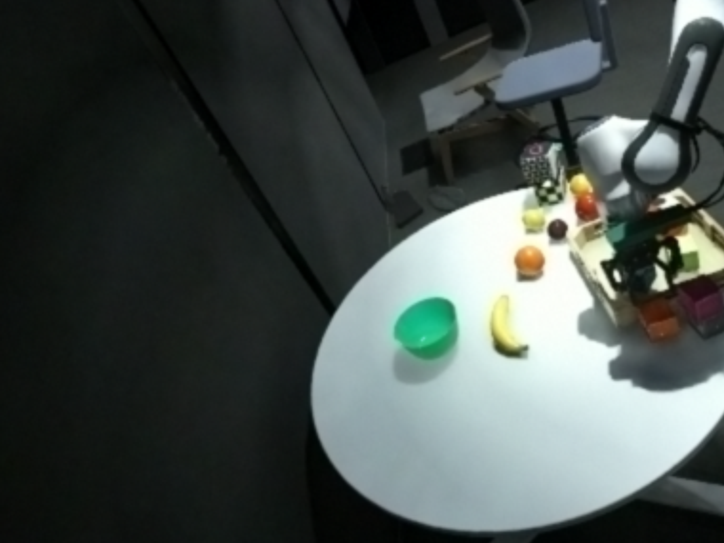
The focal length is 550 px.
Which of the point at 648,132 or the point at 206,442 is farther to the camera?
the point at 206,442

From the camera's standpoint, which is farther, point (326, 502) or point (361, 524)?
point (361, 524)

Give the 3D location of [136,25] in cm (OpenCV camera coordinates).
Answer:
(-53.9, -60.6, 138.8)

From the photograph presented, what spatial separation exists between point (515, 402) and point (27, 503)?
772 mm

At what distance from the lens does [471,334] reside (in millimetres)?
1235

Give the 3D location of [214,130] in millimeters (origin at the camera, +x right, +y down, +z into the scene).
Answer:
(-400, -402, 1584)

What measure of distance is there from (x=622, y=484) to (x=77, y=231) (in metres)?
0.974

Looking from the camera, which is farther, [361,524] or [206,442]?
[361,524]

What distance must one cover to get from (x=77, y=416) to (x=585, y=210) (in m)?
1.108

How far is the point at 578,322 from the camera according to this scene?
111.2 centimetres

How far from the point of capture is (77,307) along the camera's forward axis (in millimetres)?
908

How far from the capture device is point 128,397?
94.2cm

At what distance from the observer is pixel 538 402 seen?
1019mm

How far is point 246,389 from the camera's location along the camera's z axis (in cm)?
125.6

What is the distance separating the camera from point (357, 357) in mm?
1362

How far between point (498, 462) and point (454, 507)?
110 millimetres

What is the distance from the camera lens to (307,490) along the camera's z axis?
134.9cm
